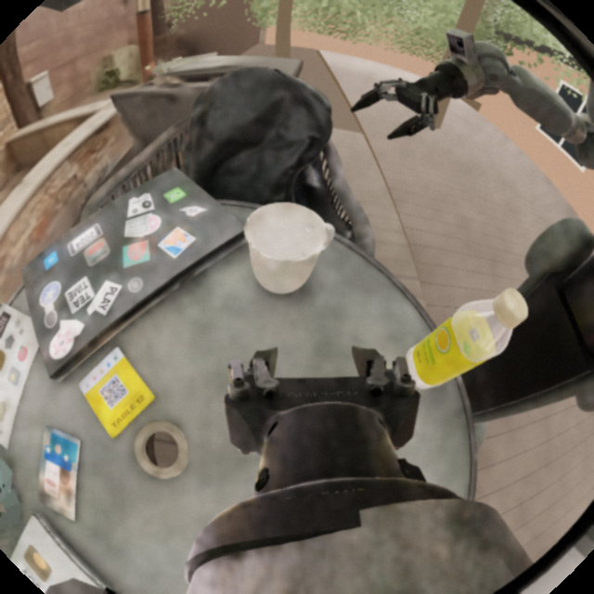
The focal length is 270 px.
Distance from the yellow card @ (116,407) to the black laptop @ (96,272), in m? -> Straight line: 0.196 m.
How wide do my fingers need to spread to hold the white mug @ (288,242), in m? -> My estimate is 0.093 m.
Camera distance of the white mug @ (288,242), in m? -> I'd estimate 0.369 m.
Tell me the distance from the camera to the yellow card @ (116,407). In m, please. -> Estimated at 0.253 m.
